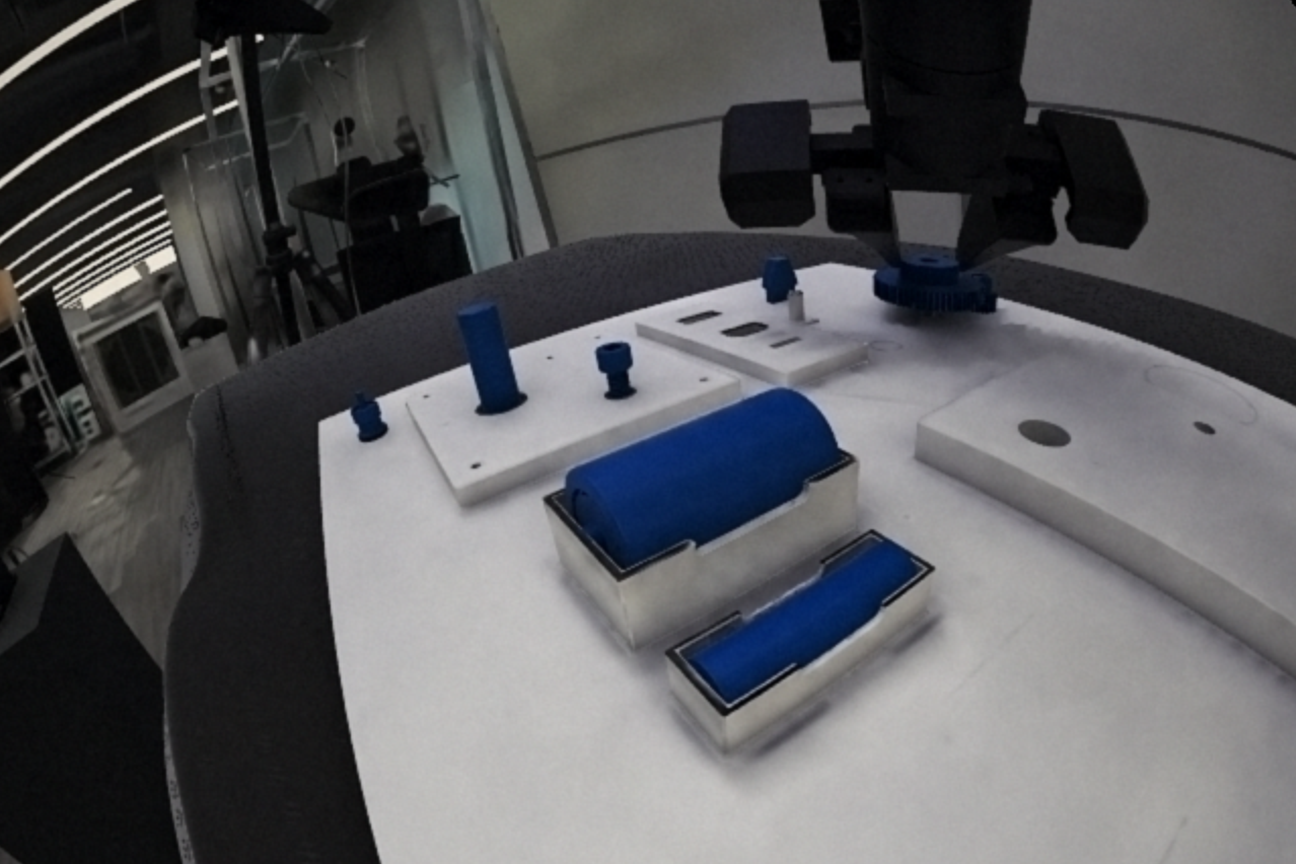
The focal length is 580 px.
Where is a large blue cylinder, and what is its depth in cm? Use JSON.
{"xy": [757, 463], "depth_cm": 11.9}
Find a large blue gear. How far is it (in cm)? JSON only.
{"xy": [911, 291], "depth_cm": 24.7}
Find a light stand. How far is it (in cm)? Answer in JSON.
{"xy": [272, 268], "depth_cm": 64.5}
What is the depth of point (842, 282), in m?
0.35
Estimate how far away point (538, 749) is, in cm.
9.9
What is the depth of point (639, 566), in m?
0.11
